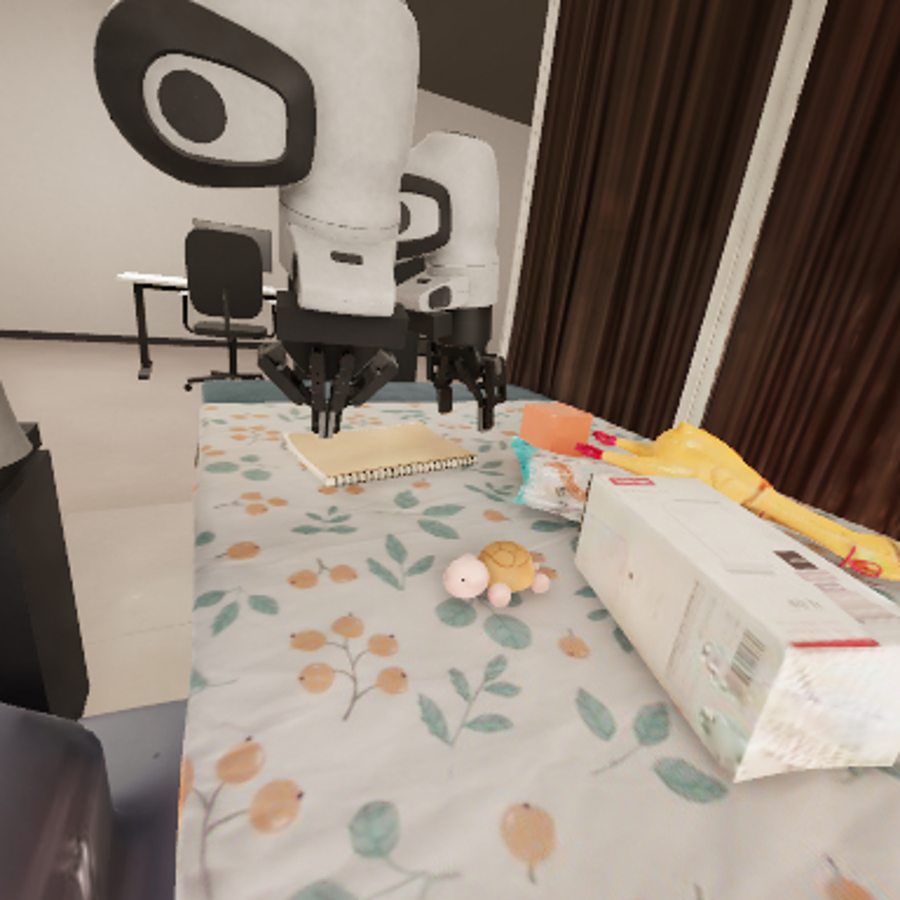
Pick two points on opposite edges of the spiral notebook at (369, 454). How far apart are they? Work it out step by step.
Real size ≈ 21.3 cm
Opposite edges: (300, 460), (463, 447)
Size in pixels = √((463 − 300)² + (460 − 447)²) = 164 px
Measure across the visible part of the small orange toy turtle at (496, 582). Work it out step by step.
Real size ≈ 4.3 cm
Opposite edges: (484, 548), (504, 604)
Size in pixels = √((504 − 484)² + (604 − 548)²) = 59 px
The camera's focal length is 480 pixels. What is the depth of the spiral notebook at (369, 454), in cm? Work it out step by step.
Distance from the camera = focal length × real size ÷ size in pixels = 480 × 21.3 ÷ 164 = 62.3 cm
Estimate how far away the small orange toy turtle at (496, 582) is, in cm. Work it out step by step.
Distance from the camera = focal length × real size ÷ size in pixels = 480 × 4.3 ÷ 59 = 35.0 cm
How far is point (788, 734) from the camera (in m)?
0.234
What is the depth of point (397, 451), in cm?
60.6
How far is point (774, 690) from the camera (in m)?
0.219
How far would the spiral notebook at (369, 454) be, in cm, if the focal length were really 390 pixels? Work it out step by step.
Distance from the camera = focal length × real size ÷ size in pixels = 390 × 21.3 ÷ 164 = 50.7 cm
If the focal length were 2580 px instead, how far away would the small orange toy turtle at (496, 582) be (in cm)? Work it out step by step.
Distance from the camera = focal length × real size ÷ size in pixels = 2580 × 4.3 ÷ 59 = 188.0 cm
